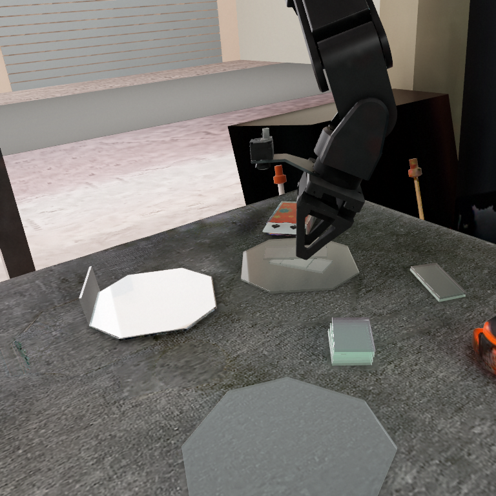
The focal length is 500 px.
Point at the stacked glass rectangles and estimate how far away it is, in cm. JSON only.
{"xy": [361, 341], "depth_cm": 45.2}
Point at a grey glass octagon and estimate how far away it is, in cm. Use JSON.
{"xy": [253, 258], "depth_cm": 65.5}
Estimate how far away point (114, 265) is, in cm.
67.5
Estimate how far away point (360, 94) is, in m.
0.512
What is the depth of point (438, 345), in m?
0.470
